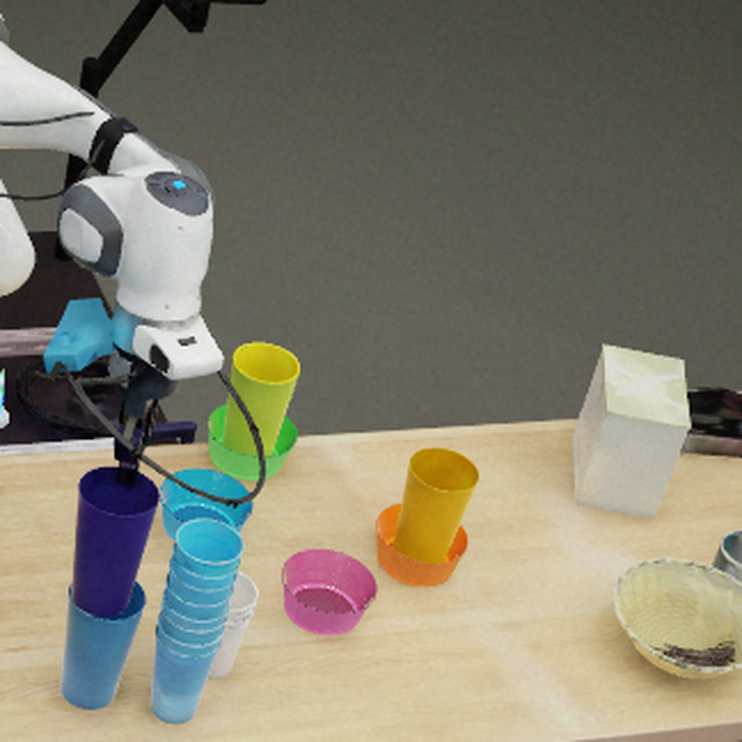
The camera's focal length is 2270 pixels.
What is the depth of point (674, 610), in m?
2.879
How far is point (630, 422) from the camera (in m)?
2.949
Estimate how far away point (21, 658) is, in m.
2.649
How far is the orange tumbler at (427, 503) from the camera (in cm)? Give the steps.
True size ≈ 7.8 cm
Edges: (402, 499), (464, 511)
Apparent size = √((464 - 402)² + (511 - 499)²) = 63 px
Distance = focal length × true size / apparent size = 2270 × 7.8 / 63 = 281.0 cm
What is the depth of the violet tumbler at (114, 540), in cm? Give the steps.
True size ≈ 14.6 cm
Edges: (109, 615), (119, 483)
Apparent size = √((119 - 109)² + (615 - 483)²) = 132 px
Distance = focal length × true size / apparent size = 2270 × 14.6 / 132 = 251.1 cm
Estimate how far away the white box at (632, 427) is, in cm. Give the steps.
True size ≈ 22.0 cm
Edges: (615, 512), (647, 353)
Apparent size = √((647 - 615)² + (512 - 353)²) = 162 px
Distance = focal length × true size / apparent size = 2270 × 22.0 / 162 = 308.3 cm
